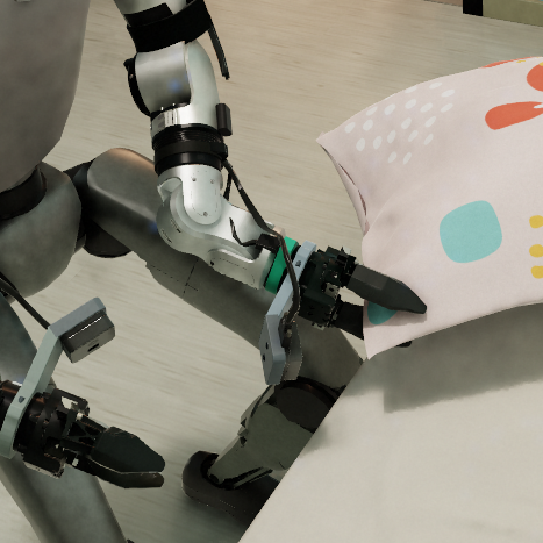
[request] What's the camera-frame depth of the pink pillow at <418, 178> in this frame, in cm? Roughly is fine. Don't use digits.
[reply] one hundred thirty-two centimetres
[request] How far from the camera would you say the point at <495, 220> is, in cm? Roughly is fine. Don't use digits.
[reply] one hundred nineteen centimetres
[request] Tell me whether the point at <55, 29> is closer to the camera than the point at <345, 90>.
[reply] yes
